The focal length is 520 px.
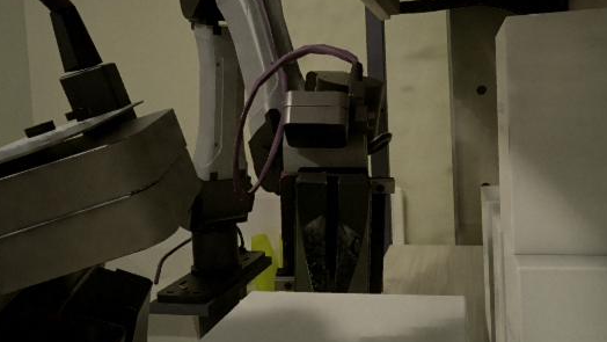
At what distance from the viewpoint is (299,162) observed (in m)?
0.37

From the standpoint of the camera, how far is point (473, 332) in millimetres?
551

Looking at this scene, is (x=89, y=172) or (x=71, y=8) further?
(x=71, y=8)

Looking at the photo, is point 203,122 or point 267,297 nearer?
point 267,297

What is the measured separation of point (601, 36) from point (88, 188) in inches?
11.72

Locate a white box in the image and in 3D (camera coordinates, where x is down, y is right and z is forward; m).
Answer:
(553,188), at (0.010, 0.154, 0.311)

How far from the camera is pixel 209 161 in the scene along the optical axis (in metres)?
0.67

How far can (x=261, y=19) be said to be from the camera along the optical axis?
0.54 m

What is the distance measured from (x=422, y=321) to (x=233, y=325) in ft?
0.28

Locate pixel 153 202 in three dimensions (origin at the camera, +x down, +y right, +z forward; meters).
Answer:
(0.006, -0.030, 0.110)

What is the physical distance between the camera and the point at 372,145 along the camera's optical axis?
38.7 centimetres

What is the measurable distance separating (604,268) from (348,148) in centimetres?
17.3

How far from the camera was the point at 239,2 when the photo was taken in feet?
1.78

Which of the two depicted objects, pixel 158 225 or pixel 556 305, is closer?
pixel 158 225

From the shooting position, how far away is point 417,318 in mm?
239

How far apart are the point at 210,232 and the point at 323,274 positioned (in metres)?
0.40

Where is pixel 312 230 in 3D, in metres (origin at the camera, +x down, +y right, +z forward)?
(0.038, 0.007, 0.344)

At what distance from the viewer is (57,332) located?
0.14 meters
